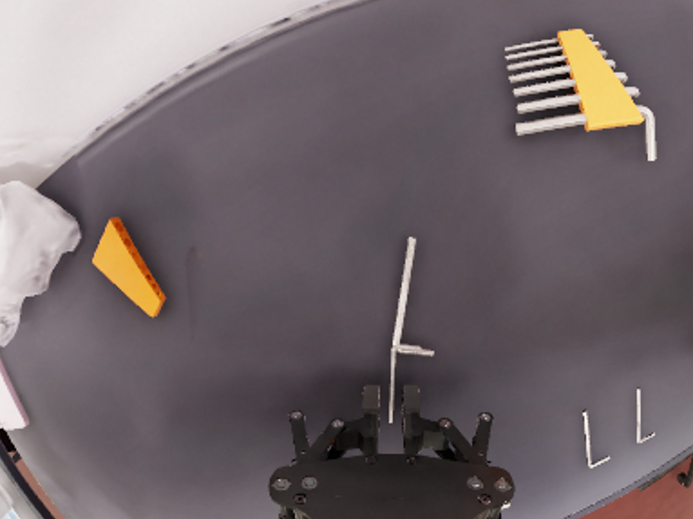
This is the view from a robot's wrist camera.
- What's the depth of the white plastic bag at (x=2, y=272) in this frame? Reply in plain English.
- That's 16.4 cm.
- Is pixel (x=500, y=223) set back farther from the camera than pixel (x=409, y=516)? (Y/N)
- Y
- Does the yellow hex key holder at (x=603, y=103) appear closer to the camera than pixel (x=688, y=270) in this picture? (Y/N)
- Y
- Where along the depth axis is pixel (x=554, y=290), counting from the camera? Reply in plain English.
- Somewhere near 18.2 cm.
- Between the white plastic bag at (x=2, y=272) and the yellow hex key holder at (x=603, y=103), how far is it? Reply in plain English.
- That's roughly 35.7 cm.
